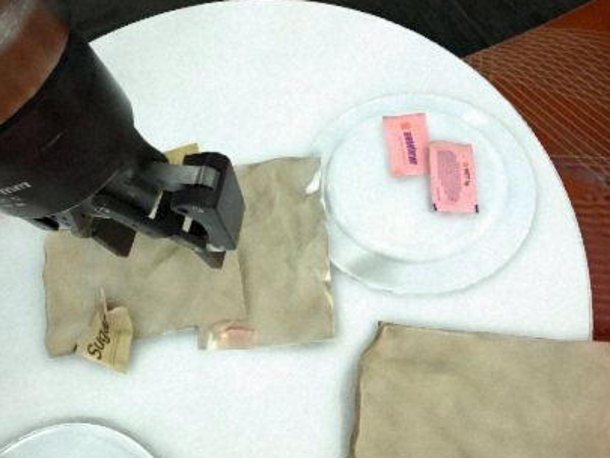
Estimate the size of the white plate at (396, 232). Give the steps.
True span: about 16.5 cm
Edges: (324, 195), (534, 195)
Span in pixels = 534 - 324 = 210 px
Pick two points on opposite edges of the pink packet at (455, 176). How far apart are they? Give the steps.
True span: about 3.5 cm
Edges: (431, 178), (475, 176)
Span in pixels = sqrt((475 - 431)^2 + (178 - 176)^2) = 44 px
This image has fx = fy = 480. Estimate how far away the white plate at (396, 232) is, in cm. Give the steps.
Depth = focal length * true span / span in pixels = 480 * 16.5 / 210 = 37.7 cm
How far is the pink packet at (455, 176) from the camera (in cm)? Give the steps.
Depth = focal length * true span / span in pixels = 480 * 3.5 / 44 = 38.2 cm
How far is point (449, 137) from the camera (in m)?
0.40
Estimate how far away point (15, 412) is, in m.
0.37
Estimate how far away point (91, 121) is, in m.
0.17
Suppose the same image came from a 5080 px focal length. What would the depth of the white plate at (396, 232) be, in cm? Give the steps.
Depth = focal length * true span / span in pixels = 5080 * 16.5 / 210 = 399.1 cm
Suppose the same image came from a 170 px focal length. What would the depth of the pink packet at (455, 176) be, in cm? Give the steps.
Depth = focal length * true span / span in pixels = 170 * 3.5 / 44 = 13.5 cm
